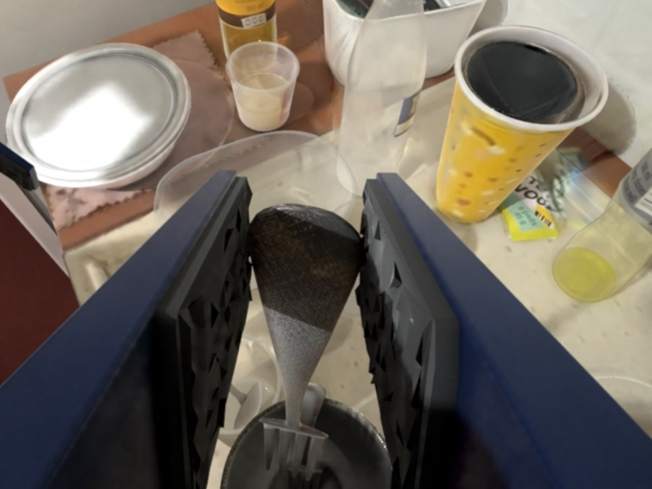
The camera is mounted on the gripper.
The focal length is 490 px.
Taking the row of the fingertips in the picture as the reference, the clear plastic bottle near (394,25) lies above it.
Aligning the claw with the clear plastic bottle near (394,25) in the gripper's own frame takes 7 cm to the right and 5 cm up.
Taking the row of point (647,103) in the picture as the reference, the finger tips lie below it.
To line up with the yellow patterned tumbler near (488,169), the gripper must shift right.
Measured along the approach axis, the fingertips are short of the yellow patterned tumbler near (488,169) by 34 cm.
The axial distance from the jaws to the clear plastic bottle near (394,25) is 32 cm.
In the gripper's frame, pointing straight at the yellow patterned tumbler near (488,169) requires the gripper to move down.
